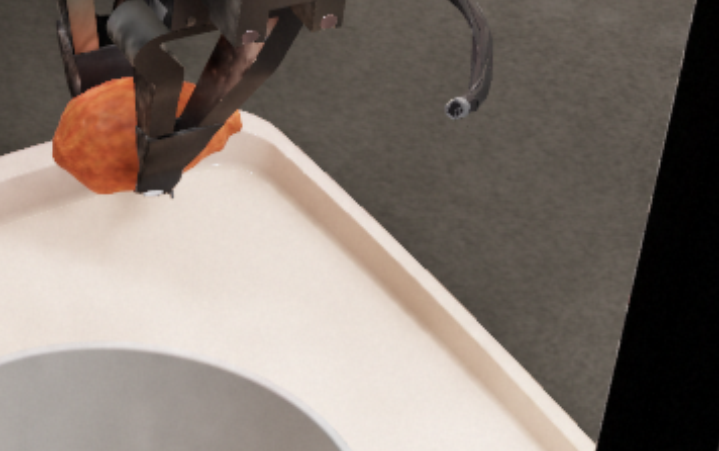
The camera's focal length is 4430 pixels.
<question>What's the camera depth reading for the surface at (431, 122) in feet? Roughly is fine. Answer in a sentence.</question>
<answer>The distance between the lens and the surface at (431, 122) is 5 feet.</answer>
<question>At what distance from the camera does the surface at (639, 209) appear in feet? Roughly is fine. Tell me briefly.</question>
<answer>The surface at (639, 209) is at a depth of 5 feet.</answer>
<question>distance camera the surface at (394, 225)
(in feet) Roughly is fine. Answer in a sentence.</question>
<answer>From where the picture was taken, the surface at (394, 225) is about 5 feet away.</answer>
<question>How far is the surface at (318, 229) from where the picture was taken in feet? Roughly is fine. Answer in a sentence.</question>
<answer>The picture puts the surface at (318, 229) at a depth of 4 feet.</answer>
